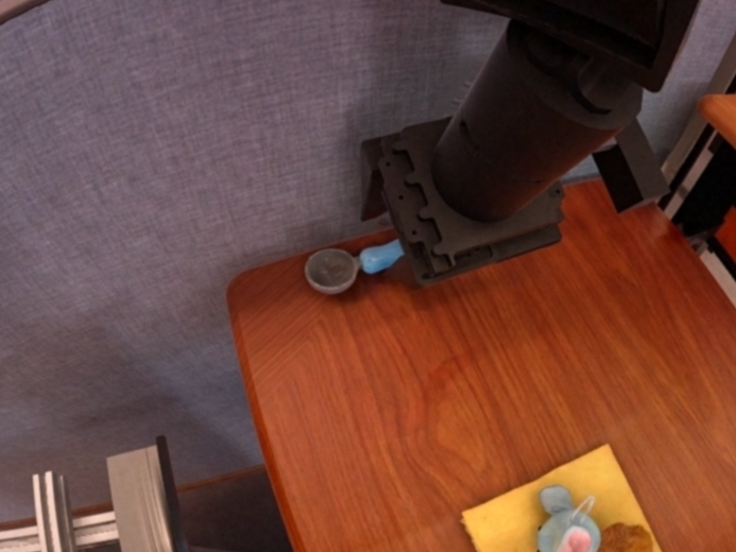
Estimate the camera's range to the scoop at (327, 272).
Answer: ~327mm
Estimate the camera's range to the spot at pixel (398, 440).
Answer: ~259mm
Estimate the camera's range to the spot at pixel (524, 19).
Answer: ~122mm
Estimate the camera's range to the spot at pixel (493, 6).
Answer: ~124mm
Estimate the camera's range to the spot at pixel (476, 88).
Answer: ~163mm
Estimate the camera's range to the spot at pixel (245, 478).
Answer: ~828mm
